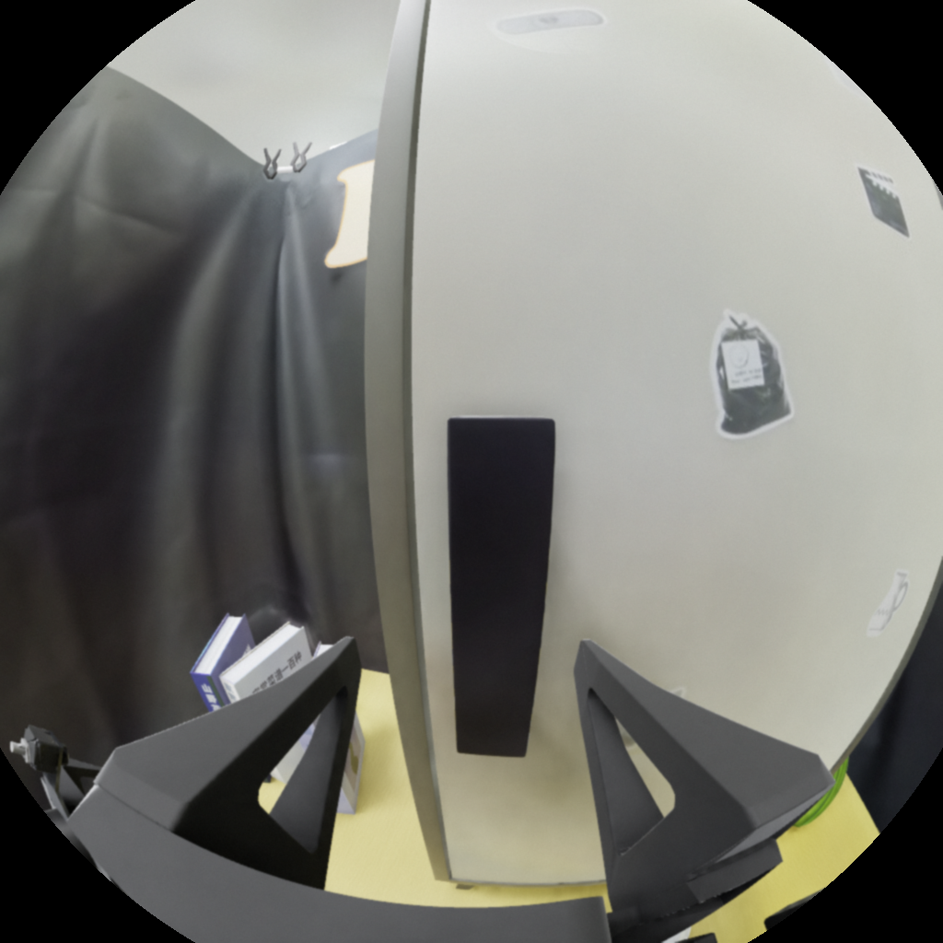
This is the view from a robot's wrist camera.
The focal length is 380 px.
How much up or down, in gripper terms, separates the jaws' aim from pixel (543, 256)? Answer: Nudge it 12.0 cm up.
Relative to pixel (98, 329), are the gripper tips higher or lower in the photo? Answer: In the photo, the gripper tips appear lower than pixel (98, 329).
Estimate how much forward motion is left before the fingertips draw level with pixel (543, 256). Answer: Roughly 5.6 cm.
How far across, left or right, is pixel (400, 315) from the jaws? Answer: About 2.5 cm left, I think.
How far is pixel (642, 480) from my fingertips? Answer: My estimate: 8.7 cm.
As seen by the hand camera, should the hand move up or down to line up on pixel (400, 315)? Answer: Move up in the image.
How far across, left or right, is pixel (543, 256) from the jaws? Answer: It comes to 2.7 cm right.
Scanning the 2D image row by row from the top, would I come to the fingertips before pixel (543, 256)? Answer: No.
